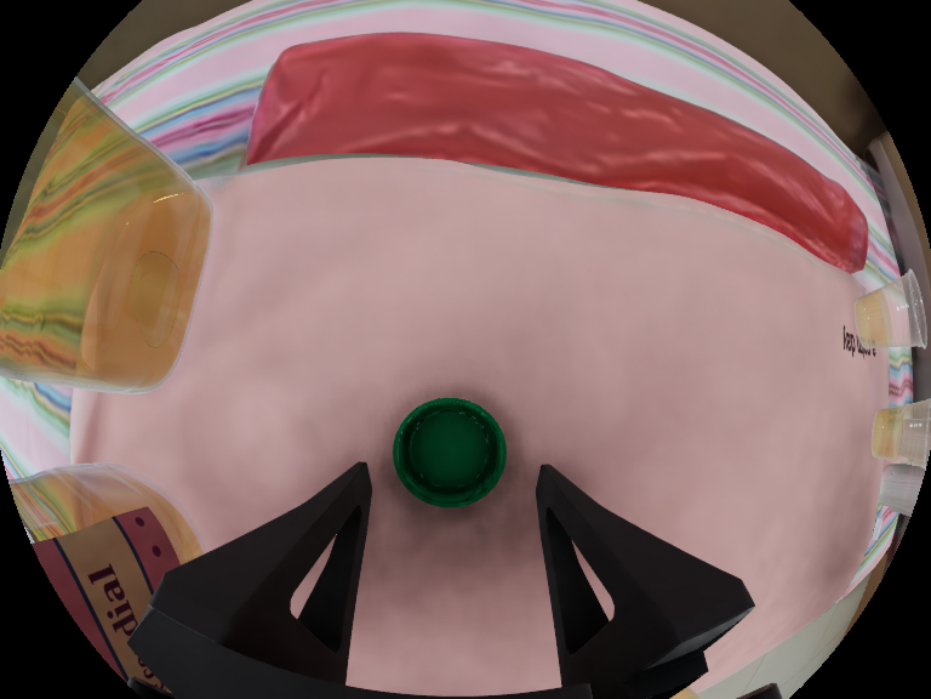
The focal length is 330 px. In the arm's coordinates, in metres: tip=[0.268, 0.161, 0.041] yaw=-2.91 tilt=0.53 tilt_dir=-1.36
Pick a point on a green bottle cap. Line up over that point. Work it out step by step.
Green bottle cap: pixel (438, 450)
Going straight down, the gripper lands at: (453, 469)
Gap right in the picture ≈ -0.006 m
Gap up in the picture ≈ 0.008 m
Picture right, in the arm's axes = (cos(yaw), sin(yaw)) = (cos(-2.91), sin(-2.91)) = (-0.973, -0.230)
Picture up, in the arm's axes = (-sin(yaw), cos(yaw)) = (0.230, -0.973)
Move = gap right * picture right + gap up * picture up = -0.006 * (-0.973, -0.230) + 0.008 * (0.230, -0.973) = (0.008, -0.006) m
Goal = tip + move = (0.268, 0.161) + (0.008, -0.006) = (0.276, 0.155) m
Length of the move = sqrt(0.008^2 + (-0.006)^2) = 0.010 m
Lined up before the move (within 0.02 m)? 0.010 < 0.02, so yes
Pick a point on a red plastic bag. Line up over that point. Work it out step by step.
Red plastic bag: pixel (600, 143)
Going straight down, the gripper lands at: (453, 469)
Gap right in the picture ≈ 0.073 m
Gap up in the picture ≈ 0.154 m
Picture right, in the arm's axes = (cos(yaw), sin(yaw)) = (cos(-2.91), sin(-2.91)) = (-0.973, -0.230)
Picture up, in the arm's axes = (-sin(yaw), cos(yaw)) = (0.230, -0.973)
Move = gap right * picture right + gap up * picture up = 0.073 * (-0.973, -0.230) + 0.154 * (0.230, -0.973) = (-0.036, -0.167) m
Goal = tip + move = (0.268, 0.161) + (-0.036, -0.167) = (0.232, -0.006) m
Length of the move = sqrt((-0.036)^2 + (-0.167)^2) = 0.171 m
Lined up before the move (within 0.02 m)? 0.171 >= 0.02, so no
